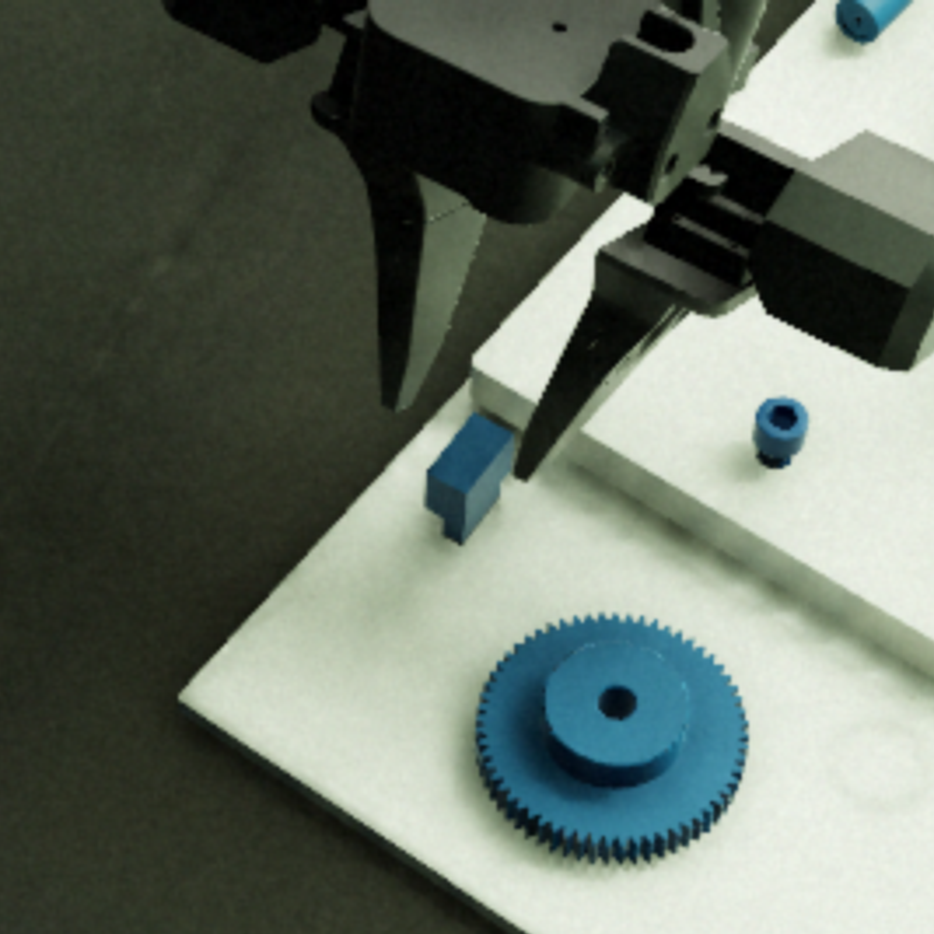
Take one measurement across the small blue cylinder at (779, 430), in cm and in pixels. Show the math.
True span: about 1.8 cm
Endpoints: (770, 468), (787, 398)
Span in the image = sqrt((787 - 770)^2 + (468 - 398)^2) = 72 px
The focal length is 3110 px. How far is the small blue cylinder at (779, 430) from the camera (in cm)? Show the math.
Distance = focal length * true span / span in the image = 3110 * 1.8 / 72 = 77.8 cm
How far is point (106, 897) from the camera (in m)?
0.713
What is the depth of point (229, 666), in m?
0.737
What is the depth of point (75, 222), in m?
0.818
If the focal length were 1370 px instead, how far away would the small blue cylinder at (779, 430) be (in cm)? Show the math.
Distance = focal length * true span / span in the image = 1370 * 1.8 / 72 = 34.2 cm
